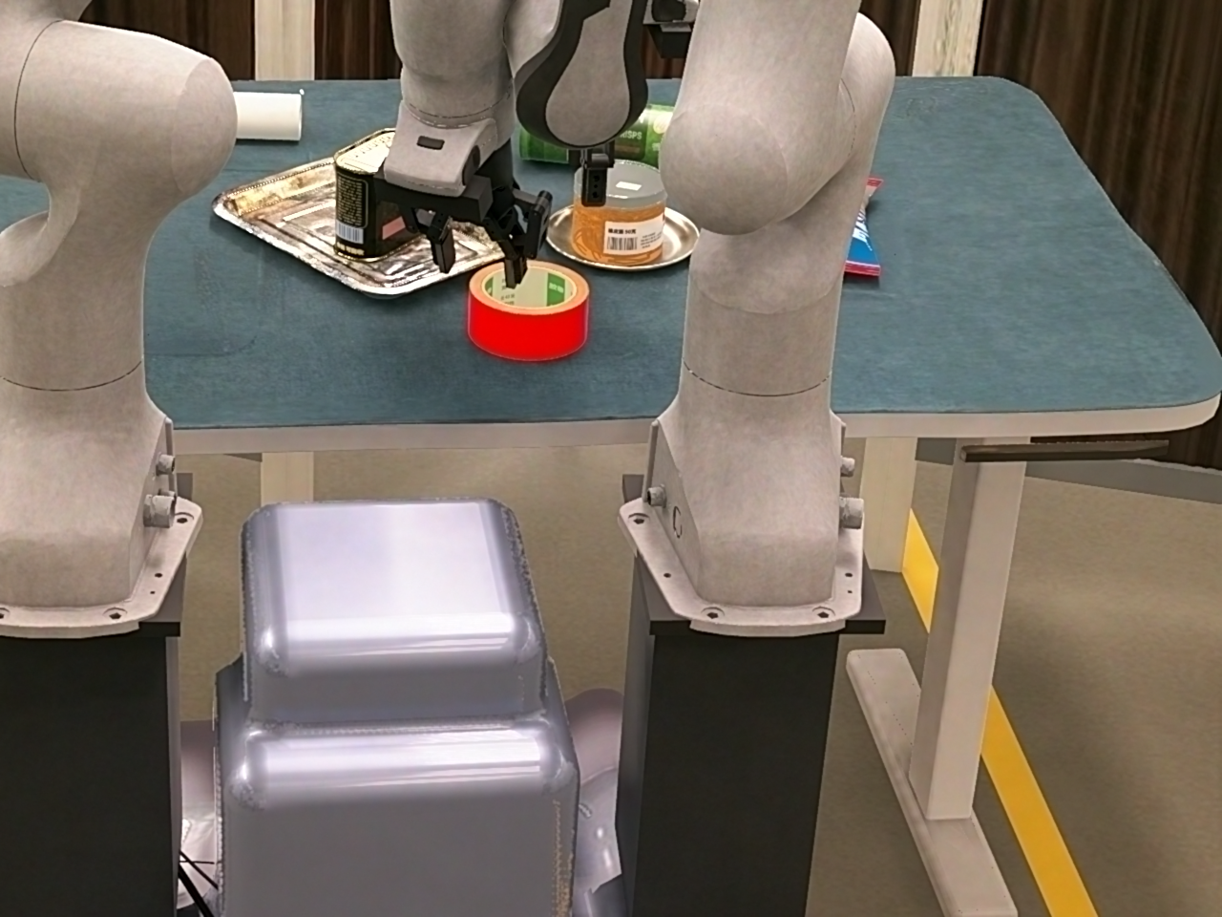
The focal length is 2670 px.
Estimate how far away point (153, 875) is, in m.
2.057
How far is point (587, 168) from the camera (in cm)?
230.9
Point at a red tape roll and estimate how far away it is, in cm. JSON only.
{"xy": [520, 333], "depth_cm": 222.7}
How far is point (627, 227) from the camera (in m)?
2.376
